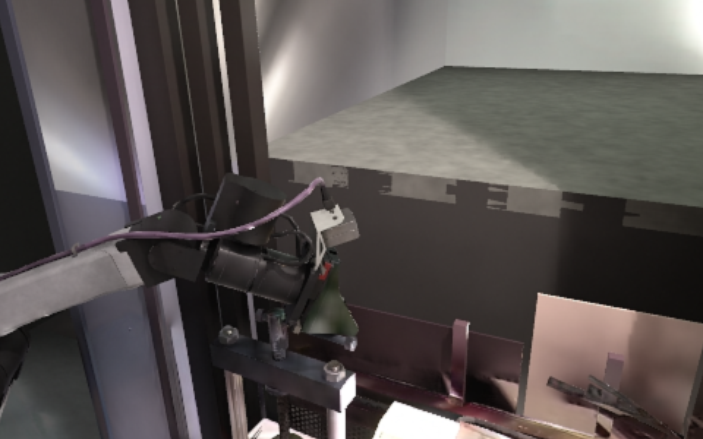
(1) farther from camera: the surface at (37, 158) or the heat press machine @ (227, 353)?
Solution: It would be the surface at (37, 158).
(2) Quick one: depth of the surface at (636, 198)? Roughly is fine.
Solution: That's 96 cm.
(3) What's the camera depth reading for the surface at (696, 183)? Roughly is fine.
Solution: It's about 102 cm away.
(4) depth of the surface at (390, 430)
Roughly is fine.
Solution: Maybe 85 cm.
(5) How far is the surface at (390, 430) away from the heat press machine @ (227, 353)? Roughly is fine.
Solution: About 27 cm apart.
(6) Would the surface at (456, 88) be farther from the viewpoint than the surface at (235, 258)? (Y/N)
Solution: Y
